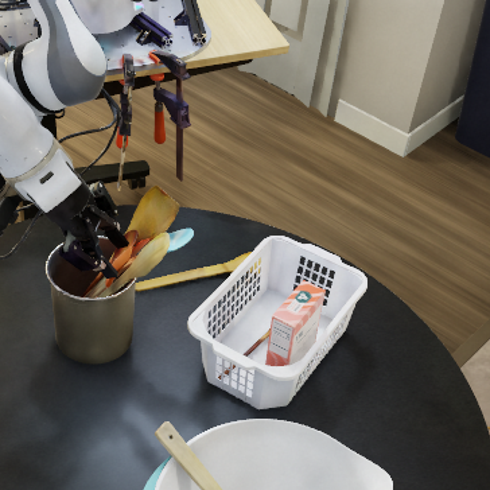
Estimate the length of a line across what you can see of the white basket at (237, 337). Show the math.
True size ≈ 29.5 cm
Opposite edges: (218, 387), (324, 250)
Size in pixels = √((324 - 218)² + (387 - 250)²) = 173 px
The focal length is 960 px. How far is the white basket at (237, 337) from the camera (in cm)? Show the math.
Distance from the camera = focal length · true size / size in pixels = 960 · 29.5 / 173 = 163.7 cm
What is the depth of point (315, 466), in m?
1.31
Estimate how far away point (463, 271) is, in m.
2.90
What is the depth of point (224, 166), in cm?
320.3
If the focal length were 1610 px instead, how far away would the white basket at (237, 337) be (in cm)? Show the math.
Distance from the camera = focal length · true size / size in pixels = 1610 · 29.5 / 173 = 274.5 cm
